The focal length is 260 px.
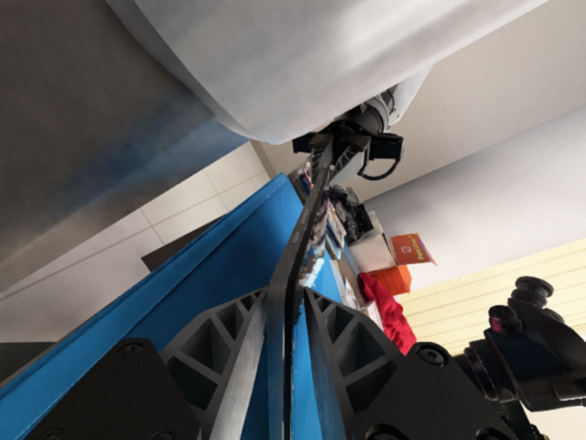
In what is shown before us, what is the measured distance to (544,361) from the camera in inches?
13.29

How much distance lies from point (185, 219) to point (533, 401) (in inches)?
53.17

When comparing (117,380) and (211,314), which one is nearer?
(117,380)

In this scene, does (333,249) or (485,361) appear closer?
(485,361)

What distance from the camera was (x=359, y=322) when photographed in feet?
0.248

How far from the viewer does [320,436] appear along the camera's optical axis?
0.756ft

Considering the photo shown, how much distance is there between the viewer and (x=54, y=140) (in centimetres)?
7.3

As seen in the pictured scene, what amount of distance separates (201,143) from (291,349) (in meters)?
0.083

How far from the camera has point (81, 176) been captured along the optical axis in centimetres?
7.9

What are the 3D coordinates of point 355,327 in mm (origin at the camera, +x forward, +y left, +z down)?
(74, -18, 30)

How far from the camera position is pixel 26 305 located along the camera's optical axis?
684 mm

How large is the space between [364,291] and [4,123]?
2.093 feet

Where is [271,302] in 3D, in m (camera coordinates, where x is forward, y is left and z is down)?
(0.087, 0.007, 0.028)

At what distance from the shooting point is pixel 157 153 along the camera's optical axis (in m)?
0.080

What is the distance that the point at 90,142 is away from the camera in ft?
0.236

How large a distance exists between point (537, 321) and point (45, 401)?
21.02 inches

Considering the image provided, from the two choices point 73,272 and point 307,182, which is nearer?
point 307,182
